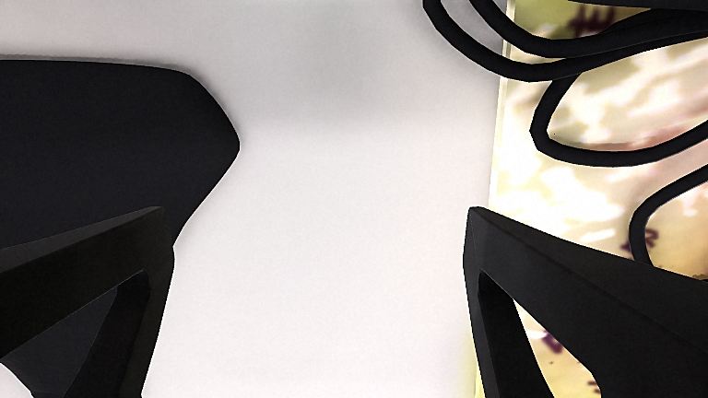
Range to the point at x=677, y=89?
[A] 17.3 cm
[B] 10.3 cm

[A]

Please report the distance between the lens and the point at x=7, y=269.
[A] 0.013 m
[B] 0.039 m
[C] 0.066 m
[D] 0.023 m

[C]

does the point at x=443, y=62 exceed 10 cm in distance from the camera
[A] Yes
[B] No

[A]

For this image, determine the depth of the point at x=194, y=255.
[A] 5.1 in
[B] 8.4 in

[B]

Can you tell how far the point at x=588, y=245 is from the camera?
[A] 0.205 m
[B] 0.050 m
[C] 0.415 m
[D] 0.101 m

[A]

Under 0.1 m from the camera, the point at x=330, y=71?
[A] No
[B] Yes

[A]

